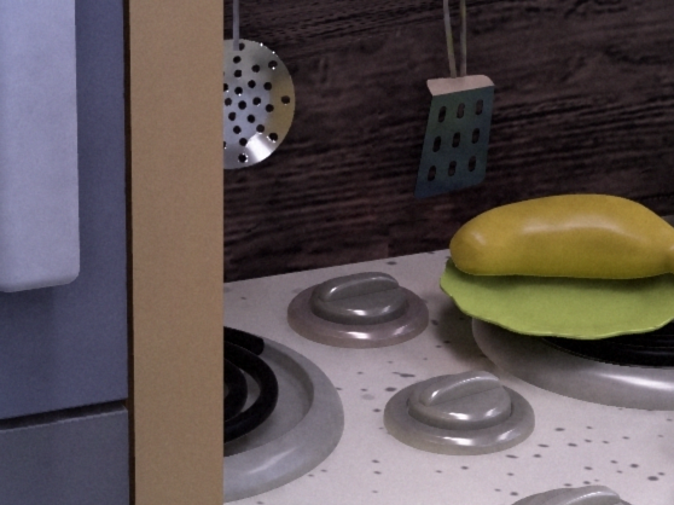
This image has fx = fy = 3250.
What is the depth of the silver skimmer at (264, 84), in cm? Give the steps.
True size ≈ 2.5 cm
Opposite edges: (227, 84), (293, 84)
Size in the image = 293 - 227 = 66 px
Distance from the camera = focal length · true size / size in the image = 3250 · 2.5 / 66 = 123.1 cm
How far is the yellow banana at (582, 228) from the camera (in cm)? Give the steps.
True size ≈ 3.2 cm
Opposite edges: (580, 277), (584, 194)
Size in the image = √((584 - 580)² + (277 - 194)²) = 83 px
Distance from the camera = focal length · true size / size in the image = 3250 · 3.2 / 83 = 125.3 cm
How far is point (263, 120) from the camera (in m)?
1.247
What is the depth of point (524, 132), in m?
1.324
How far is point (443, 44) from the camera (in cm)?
129.2
